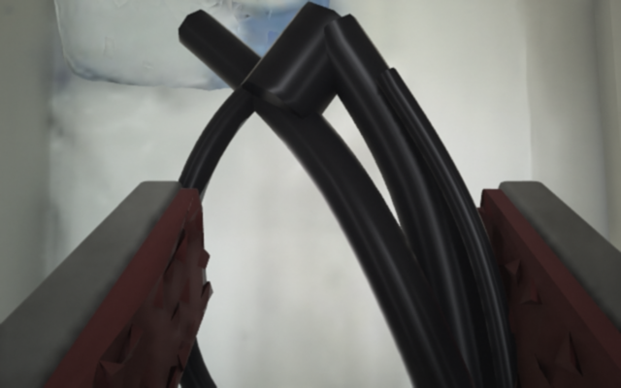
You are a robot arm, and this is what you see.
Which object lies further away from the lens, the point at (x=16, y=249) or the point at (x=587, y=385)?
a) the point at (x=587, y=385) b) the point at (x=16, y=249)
b
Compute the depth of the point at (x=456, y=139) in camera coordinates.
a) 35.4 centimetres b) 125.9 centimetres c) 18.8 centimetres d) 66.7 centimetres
c
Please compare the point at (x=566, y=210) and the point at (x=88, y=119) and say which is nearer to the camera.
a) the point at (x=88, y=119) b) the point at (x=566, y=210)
b
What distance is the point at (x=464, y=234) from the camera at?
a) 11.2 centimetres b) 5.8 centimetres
b
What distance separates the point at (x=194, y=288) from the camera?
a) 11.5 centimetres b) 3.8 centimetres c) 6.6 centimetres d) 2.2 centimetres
c
